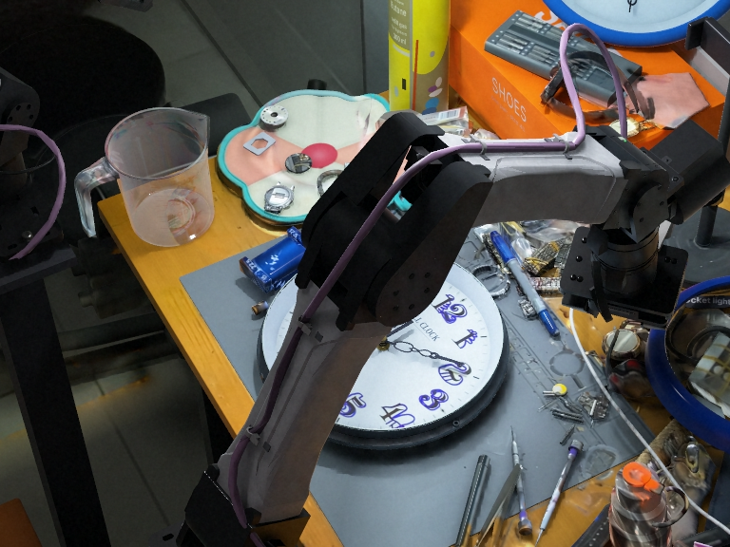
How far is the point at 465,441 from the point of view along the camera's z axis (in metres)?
1.544

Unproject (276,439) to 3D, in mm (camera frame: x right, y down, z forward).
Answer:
(-66, 123, 1238)

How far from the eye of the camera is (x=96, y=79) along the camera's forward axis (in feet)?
9.838

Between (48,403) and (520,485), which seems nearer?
(520,485)

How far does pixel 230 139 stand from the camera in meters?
1.811

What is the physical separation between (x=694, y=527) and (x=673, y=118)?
0.431 meters

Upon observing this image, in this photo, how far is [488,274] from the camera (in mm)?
1681

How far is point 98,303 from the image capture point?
7.822 ft

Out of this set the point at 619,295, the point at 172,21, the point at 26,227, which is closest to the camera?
the point at 619,295

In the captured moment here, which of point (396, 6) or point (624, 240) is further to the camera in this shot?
point (396, 6)

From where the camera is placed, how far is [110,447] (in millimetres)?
2635

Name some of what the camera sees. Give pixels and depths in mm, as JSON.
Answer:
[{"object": "grey screwdriver kit", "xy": [515, 45], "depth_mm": 1732}, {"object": "clear measuring jug", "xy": [166, 208], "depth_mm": 1672}, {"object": "blue ring", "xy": [664, 386], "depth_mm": 1514}]

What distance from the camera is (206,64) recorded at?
3.246 m

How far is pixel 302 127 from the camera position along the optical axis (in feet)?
5.971

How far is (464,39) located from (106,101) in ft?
4.312

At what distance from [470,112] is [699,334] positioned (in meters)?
0.392

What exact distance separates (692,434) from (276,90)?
5.785 ft

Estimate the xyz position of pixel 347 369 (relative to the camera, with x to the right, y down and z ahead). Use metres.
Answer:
(-0.013, 0.071, 1.221)
